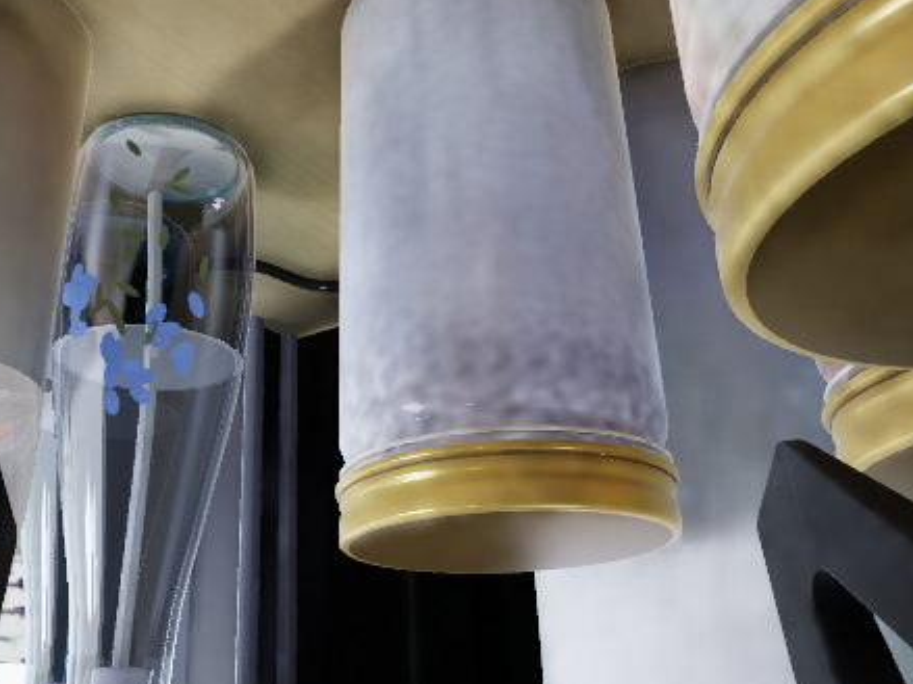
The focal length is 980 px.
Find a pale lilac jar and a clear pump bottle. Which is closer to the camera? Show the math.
Pale lilac jar: pixel (435, 327), depth ~ 23.9 cm
Clear pump bottle: pixel (115, 327), depth ~ 32.4 cm
Depths: 23.9 < 32.4
Closer: pale lilac jar
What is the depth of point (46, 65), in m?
0.29
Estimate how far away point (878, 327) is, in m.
0.12
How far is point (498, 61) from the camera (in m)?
0.27
